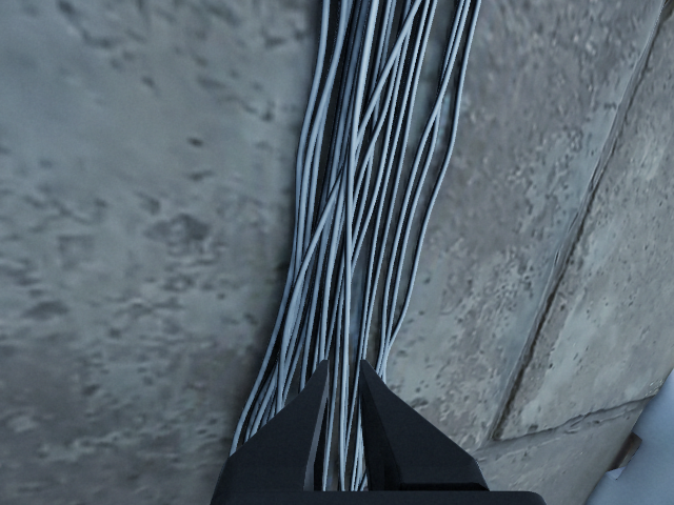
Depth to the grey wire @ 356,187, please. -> About 0.165 m.
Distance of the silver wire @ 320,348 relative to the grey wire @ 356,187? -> About 0.087 m, straight-line.
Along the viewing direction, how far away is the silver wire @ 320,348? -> It's about 0.177 m away.
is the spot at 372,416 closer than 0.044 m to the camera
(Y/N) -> N
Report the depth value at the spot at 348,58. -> Roughly 0.145 m.
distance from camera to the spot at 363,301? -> Roughly 0.195 m from the viewpoint.
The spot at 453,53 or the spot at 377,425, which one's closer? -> The closer one is the spot at 377,425.
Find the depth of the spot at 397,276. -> Its depth is about 0.200 m.
